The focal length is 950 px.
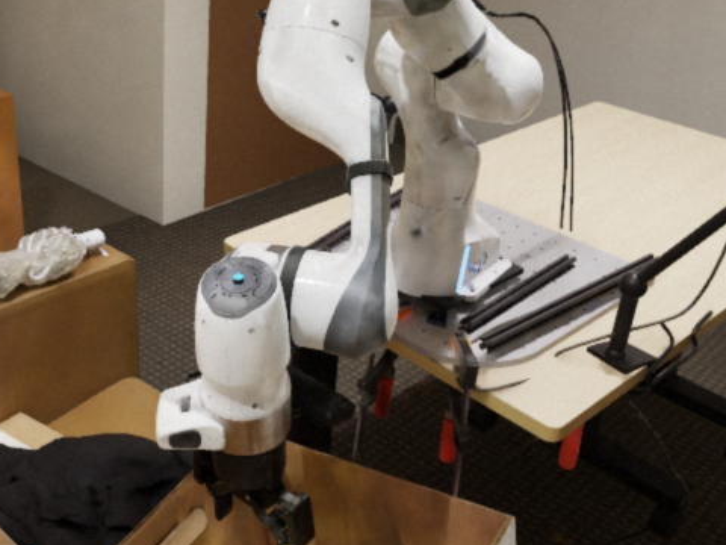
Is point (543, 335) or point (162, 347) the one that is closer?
point (543, 335)

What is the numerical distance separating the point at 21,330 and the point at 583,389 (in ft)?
2.936

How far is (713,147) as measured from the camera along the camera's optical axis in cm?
219.3

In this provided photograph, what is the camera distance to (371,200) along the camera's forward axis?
3.004 ft

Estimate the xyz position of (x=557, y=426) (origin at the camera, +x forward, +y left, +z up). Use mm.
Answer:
(1255, -250, -198)

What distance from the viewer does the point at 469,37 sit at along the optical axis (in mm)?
1235

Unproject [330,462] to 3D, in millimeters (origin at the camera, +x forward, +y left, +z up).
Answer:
(1196, 41, -237)

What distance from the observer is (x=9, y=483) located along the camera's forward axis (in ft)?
4.315

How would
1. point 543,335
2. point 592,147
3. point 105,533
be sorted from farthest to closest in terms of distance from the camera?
point 592,147, point 543,335, point 105,533

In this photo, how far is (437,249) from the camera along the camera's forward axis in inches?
56.29

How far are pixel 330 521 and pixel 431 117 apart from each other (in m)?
0.581

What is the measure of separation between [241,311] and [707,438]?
2.056 m

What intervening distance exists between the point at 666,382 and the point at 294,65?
5.975 feet

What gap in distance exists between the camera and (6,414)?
5.179ft

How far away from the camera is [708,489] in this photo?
2378mm

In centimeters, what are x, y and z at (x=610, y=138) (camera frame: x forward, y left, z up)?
(220.7, -56.4, 30.7)

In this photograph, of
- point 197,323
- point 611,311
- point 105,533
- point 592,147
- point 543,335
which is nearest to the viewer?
point 197,323

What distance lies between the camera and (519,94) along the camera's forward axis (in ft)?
4.187

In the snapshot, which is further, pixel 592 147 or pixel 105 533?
pixel 592 147

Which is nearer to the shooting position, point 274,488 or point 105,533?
point 274,488

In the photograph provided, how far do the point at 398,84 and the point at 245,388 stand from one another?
0.651 metres

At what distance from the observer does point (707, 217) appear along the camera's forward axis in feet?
6.096

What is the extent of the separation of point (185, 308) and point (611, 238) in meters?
1.545
